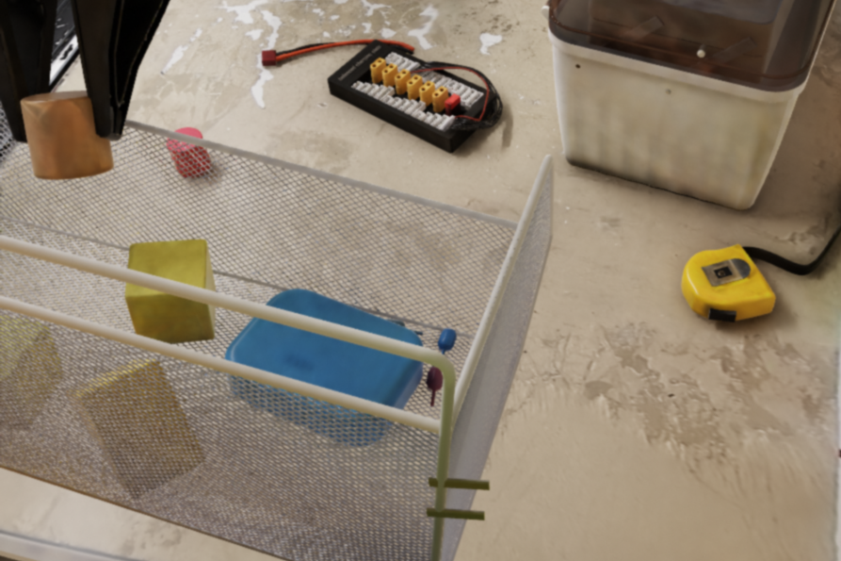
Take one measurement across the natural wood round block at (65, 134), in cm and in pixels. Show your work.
Actual size: about 2.5 cm
Endpoints: (27, 142), (94, 129)
Size in pixels = sqrt((94 - 27)^2 + (142 - 129)^2) = 68 px
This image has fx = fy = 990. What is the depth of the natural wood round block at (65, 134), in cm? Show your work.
Depth = focal length * actual size / size in pixels = 990 * 2.5 / 68 = 36.4 cm
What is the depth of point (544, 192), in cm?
33.4
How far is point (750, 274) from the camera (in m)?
0.71
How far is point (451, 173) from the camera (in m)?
0.82
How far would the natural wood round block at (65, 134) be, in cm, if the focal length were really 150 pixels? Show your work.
Depth = focal length * actual size / size in pixels = 150 * 2.5 / 68 = 5.5 cm
